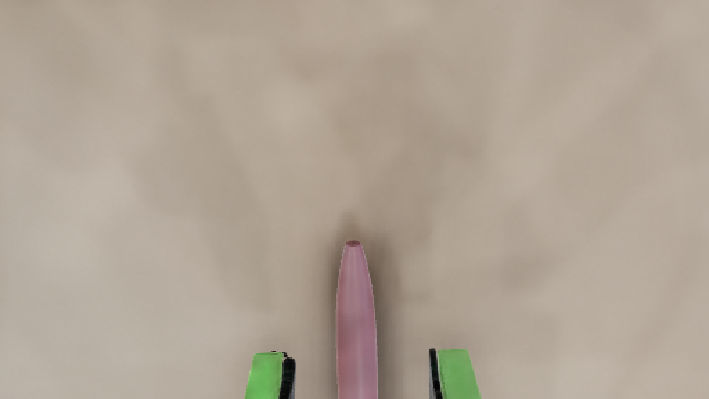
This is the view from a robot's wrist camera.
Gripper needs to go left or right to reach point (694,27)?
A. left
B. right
B.
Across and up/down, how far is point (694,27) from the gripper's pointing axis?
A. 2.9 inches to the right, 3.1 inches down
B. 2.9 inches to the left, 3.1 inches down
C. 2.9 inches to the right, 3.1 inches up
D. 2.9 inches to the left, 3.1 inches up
C.
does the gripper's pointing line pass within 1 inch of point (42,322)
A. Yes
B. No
B.
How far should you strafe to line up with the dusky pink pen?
0.1 inches to the left
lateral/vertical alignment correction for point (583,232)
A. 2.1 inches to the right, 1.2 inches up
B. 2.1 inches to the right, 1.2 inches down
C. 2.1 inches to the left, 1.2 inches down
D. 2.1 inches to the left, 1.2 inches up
A.
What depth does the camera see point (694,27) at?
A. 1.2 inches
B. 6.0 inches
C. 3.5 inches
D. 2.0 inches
B.
